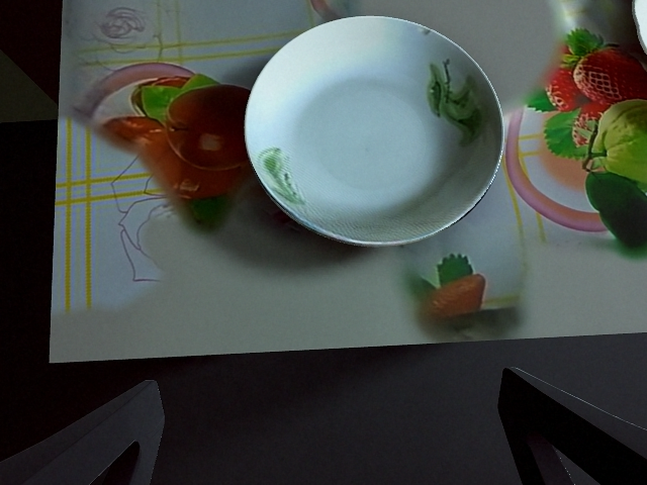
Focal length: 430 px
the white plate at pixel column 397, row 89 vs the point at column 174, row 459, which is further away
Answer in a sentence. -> Between the white plate at pixel column 397, row 89 and the point at column 174, row 459, the greater distance from the camera belongs to the point at column 174, row 459.
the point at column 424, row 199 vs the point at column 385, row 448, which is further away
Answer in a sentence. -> Between the point at column 424, row 199 and the point at column 385, row 448, the greater distance from the camera belongs to the point at column 385, row 448.
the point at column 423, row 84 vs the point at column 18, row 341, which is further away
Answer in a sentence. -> Between the point at column 423, row 84 and the point at column 18, row 341, the greater distance from the camera belongs to the point at column 18, row 341.
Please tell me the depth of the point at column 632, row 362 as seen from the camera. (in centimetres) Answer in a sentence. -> The picture puts the point at column 632, row 362 at a depth of 102.8 cm.
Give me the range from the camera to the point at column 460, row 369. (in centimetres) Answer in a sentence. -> Looking through the camera, the point at column 460, row 369 is about 102.4 cm away.
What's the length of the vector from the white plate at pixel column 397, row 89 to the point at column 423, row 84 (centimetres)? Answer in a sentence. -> A straight line from the white plate at pixel column 397, row 89 to the point at column 423, row 84 would be 1.7 cm long.
